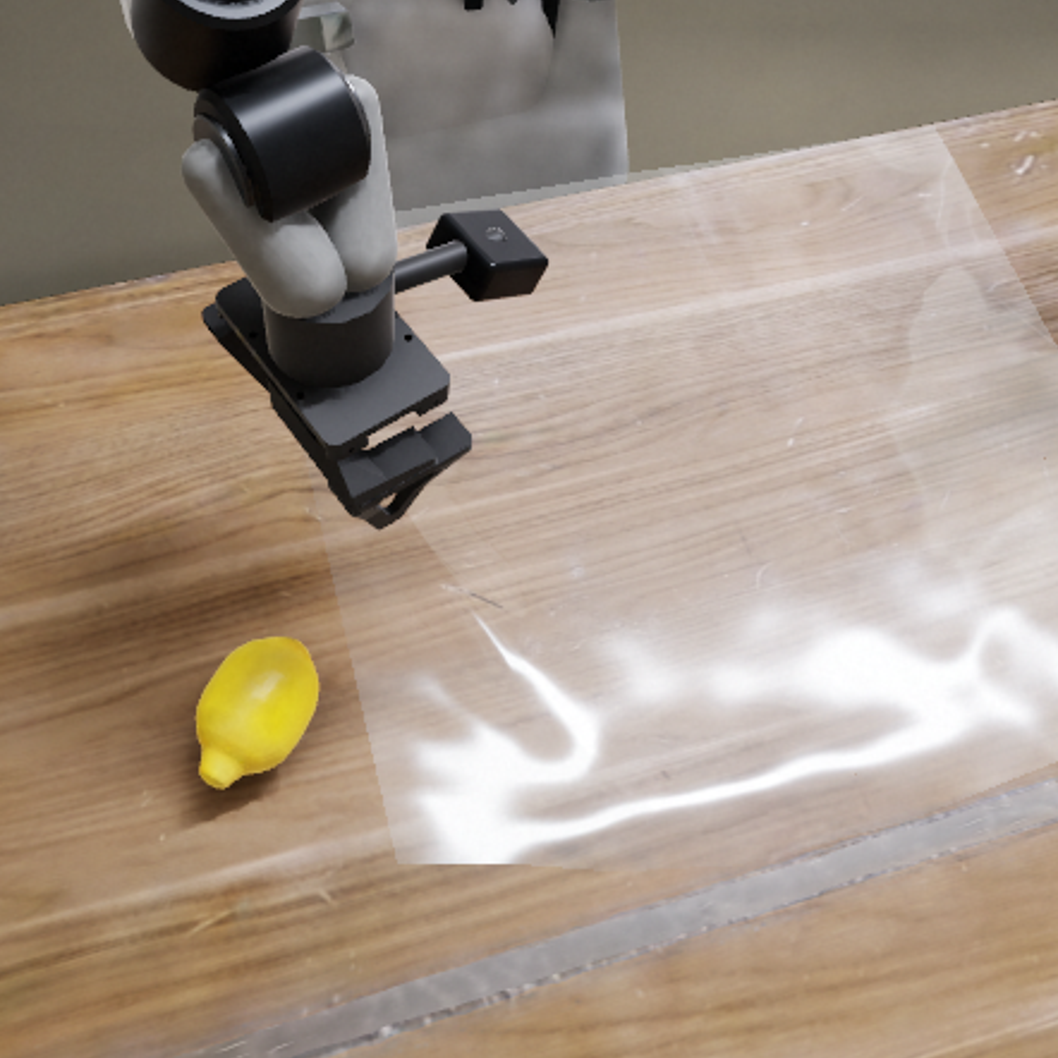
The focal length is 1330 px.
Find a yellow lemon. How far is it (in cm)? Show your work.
Position in the image: (254, 738)
Edges: (257, 639), (257, 772)
Size in pixels = 772 − 639 = 133 px
Actual size ≈ 6.8 cm
Distance from the camera = focal length × actual size ÷ size in pixels = 1330 × 6.8 ÷ 133 = 68.0 cm
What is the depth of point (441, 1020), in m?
0.653
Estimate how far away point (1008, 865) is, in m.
0.698
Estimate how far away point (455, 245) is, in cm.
60.7
